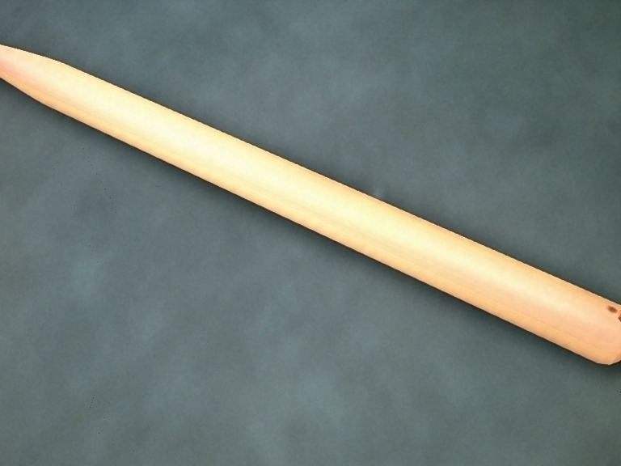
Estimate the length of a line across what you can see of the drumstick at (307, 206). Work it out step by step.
Physical size: about 1.5 cm
Edges: (300, 224), (322, 175)
Apparent size = sqrt((322 - 300)^2 + (224 - 175)^2) = 54 px
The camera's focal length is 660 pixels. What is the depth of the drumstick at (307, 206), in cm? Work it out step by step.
Depth = focal length * physical size / apparent size = 660 * 1.5 / 54 = 18.3 cm
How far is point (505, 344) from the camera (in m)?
0.17
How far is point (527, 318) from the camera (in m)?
0.16
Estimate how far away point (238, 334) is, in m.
0.19
